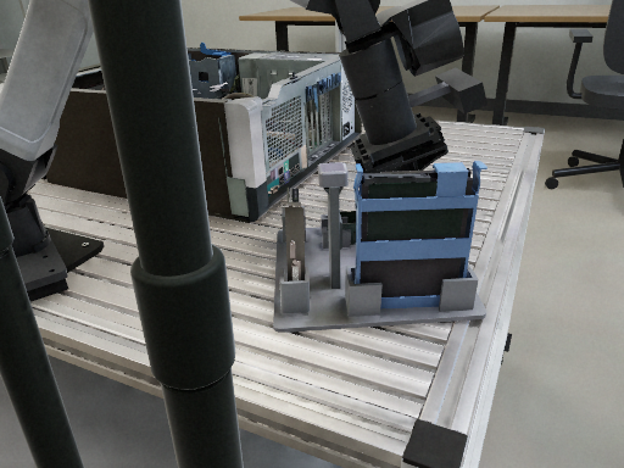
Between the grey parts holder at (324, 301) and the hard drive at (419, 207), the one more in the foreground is the hard drive.
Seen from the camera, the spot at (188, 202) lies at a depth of 22 cm.
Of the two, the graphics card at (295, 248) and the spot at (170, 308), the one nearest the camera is the spot at (170, 308).
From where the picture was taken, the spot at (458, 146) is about 101 cm away.
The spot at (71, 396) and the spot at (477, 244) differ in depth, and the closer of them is the spot at (477, 244).
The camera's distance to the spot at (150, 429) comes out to 105 cm.
